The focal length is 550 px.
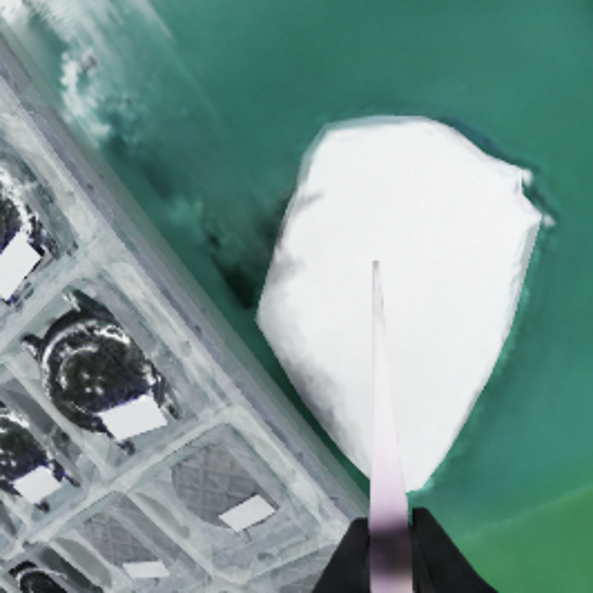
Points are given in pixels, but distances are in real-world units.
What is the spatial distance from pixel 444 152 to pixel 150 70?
10.3cm

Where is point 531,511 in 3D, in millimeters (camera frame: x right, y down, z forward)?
(112, 100, 227)

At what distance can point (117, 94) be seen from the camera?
0.597ft

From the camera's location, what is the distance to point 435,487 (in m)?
0.223

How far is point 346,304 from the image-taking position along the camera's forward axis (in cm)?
19.1

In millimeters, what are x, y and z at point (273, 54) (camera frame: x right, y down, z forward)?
(-10, -82, 173)

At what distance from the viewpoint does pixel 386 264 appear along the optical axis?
0.606ft

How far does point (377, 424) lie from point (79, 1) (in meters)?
0.181

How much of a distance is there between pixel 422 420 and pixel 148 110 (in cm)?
15.4

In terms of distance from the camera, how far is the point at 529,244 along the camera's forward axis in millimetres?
178

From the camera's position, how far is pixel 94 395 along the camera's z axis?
16.3 cm

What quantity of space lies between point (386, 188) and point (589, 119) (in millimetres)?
76

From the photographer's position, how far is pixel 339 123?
6.87 inches

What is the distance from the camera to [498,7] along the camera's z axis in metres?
0.159

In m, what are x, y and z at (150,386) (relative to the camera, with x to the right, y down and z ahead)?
(-0.045, 0.026, 0.161)

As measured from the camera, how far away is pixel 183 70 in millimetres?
178
